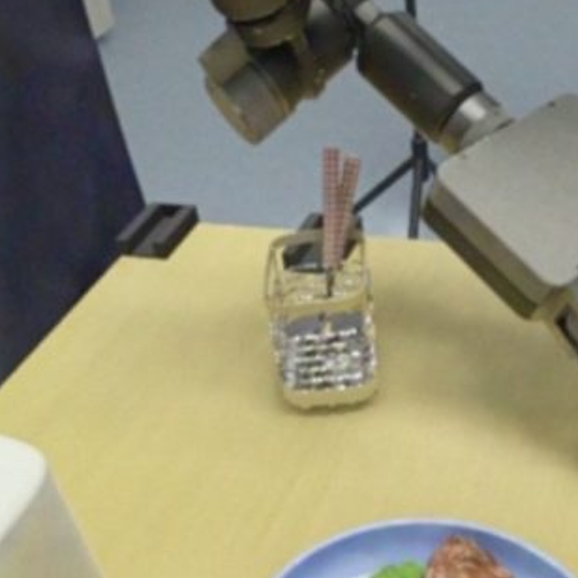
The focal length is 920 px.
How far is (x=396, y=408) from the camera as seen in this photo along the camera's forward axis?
712mm

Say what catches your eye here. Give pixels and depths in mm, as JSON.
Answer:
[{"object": "wire cutlery holder", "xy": [336, 396], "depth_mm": 711}]

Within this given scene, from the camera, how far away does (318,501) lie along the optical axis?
2.102ft

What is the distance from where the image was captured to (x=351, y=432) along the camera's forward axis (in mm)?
696

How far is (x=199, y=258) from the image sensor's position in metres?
0.95

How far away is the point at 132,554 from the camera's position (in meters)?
0.63

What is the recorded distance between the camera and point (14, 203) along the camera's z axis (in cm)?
204.9

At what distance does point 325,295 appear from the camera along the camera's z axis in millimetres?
740

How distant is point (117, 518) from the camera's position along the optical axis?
0.66 meters

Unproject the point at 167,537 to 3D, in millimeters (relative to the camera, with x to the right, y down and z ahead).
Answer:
(-86, 176, 634)
